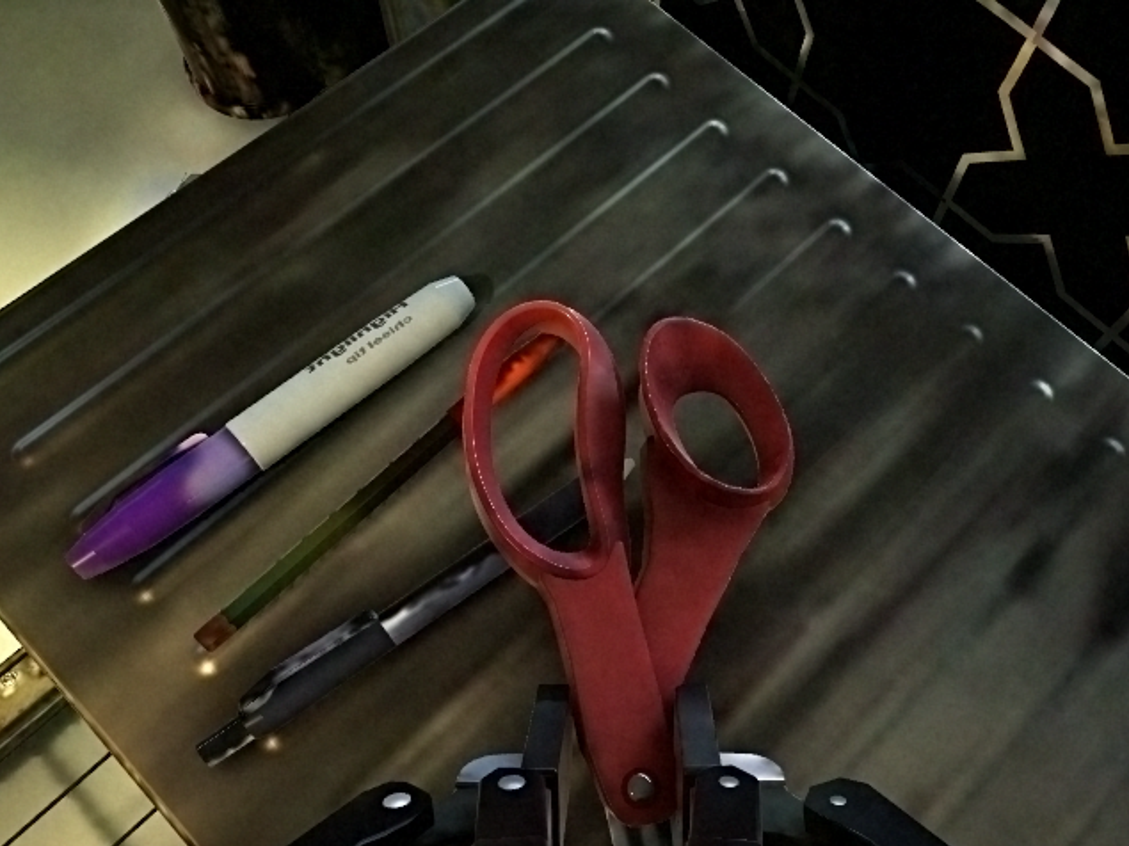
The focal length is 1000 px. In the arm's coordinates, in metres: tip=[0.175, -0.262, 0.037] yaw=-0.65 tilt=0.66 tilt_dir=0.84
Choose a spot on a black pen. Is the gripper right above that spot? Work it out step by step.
Black pen: at (468, 574)
Where the gripper would land: (615, 756)
Error right in the picture ≈ -0.041 m
Error up in the picture ≈ 0.048 m
Picture right, in the arm's axes = (cos(yaw), sin(yaw)) = (cos(-0.65), sin(-0.65)) = (0.796, -0.605)
Picture up, in the arm's axes = (-sin(yaw), cos(yaw)) = (0.605, 0.796)
Move = error right * picture right + error up * picture up = -0.041 * (0.796, -0.605) + 0.048 * (0.605, 0.796) = (-0.004, 0.063) m
Goal = tip + move = (0.175, -0.262) + (-0.004, 0.063) = (0.171, -0.199) m
Length of the move = sqrt((-0.004)^2 + 0.063^2) = 0.063 m
Lined up (within 0.02 m)? 0.063 >= 0.02, so no
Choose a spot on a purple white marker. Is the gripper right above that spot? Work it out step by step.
Purple white marker: at (338, 372)
Where the gripper would land: (615, 756)
Error right in the picture ≈ -0.082 m
Error up in the picture ≈ 0.107 m
Picture right, in the arm's axes = (cos(yaw), sin(yaw)) = (cos(-0.65), sin(-0.65)) = (0.796, -0.605)
Picture up, in the arm's axes = (-sin(yaw), cos(yaw)) = (0.605, 0.796)
Move = error right * picture right + error up * picture up = -0.082 * (0.796, -0.605) + 0.107 * (0.605, 0.796) = (-0.001, 0.135) m
Goal = tip + move = (0.175, -0.262) + (-0.001, 0.135) = (0.174, -0.127) m
Length of the move = sqrt((-0.001)^2 + 0.135^2) = 0.135 m
Lined up (within 0.02 m)? 0.135 >= 0.02, so no
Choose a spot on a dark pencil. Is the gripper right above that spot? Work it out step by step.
Dark pencil: at (424, 452)
Where the gripper would land: (615, 756)
Error right in the picture ≈ -0.057 m
Error up in the picture ≈ 0.086 m
Picture right, in the arm's axes = (cos(yaw), sin(yaw)) = (cos(-0.65), sin(-0.65)) = (0.796, -0.605)
Picture up, in the arm's axes = (-sin(yaw), cos(yaw)) = (0.605, 0.796)
Move = error right * picture right + error up * picture up = -0.057 * (0.796, -0.605) + 0.086 * (0.605, 0.796) = (0.007, 0.103) m
Goal = tip + move = (0.175, -0.262) + (0.007, 0.103) = (0.182, -0.159) m
Length of the move = sqrt(0.007^2 + 0.103^2) = 0.103 m
Lined up (within 0.02 m)? 0.103 >= 0.02, so no
